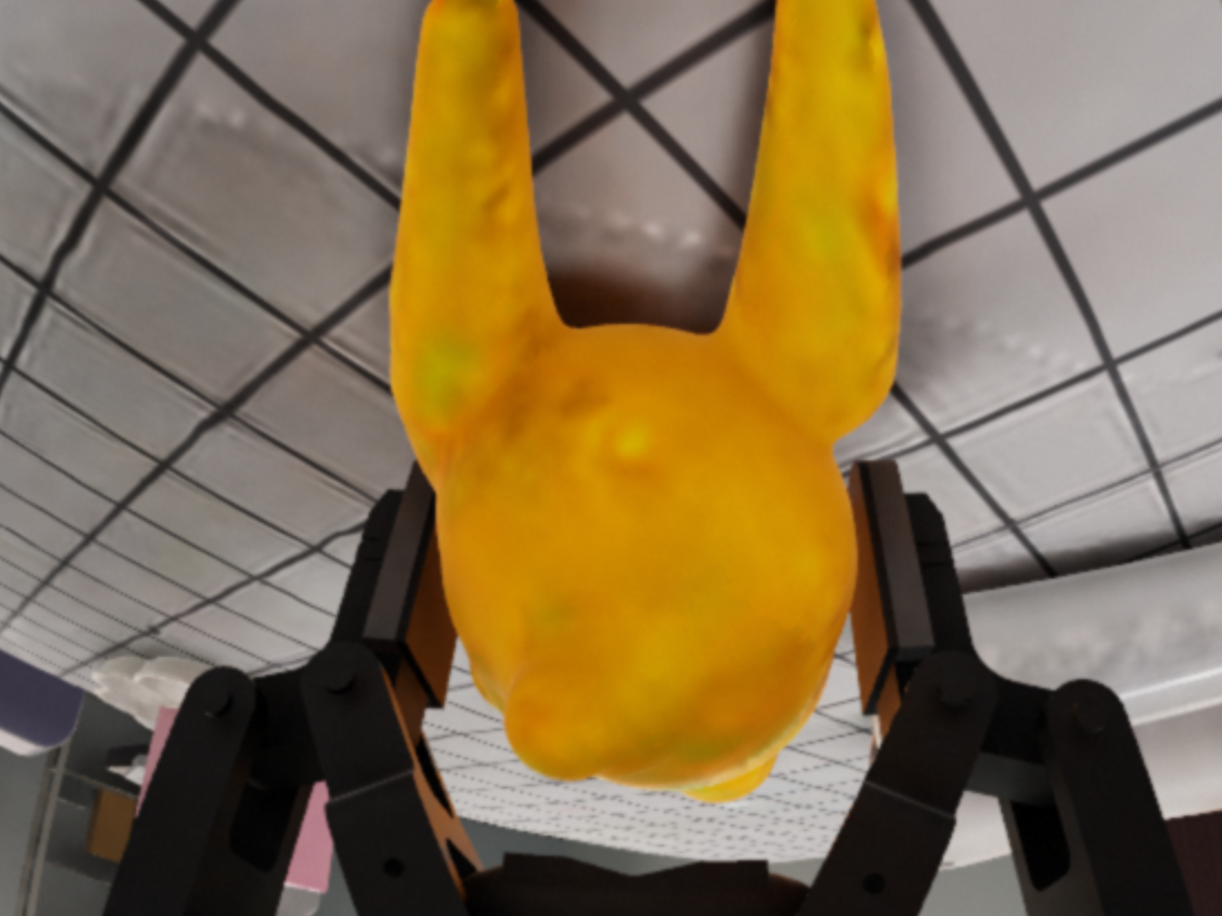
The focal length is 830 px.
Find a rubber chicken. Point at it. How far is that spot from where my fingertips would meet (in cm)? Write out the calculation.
Where the fingertips would meet: at (655, 496), depth ≈ 14.0 cm
Rubber chicken: at (675, 584), depth ≈ 9.7 cm
Forward = object depth - fingertip depth = 9.7 - 14.0 = -4.3 cm
Right of the fingertips ≈ 0.5 cm
Down from the fingertips ≈ 0.4 cm
Distance = √(forward² + right² + down²) = √((-4.3)² + 0.5² + 0.4²) = 4.3 cm
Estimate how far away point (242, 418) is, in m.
0.159
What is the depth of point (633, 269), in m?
0.128
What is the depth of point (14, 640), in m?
0.315
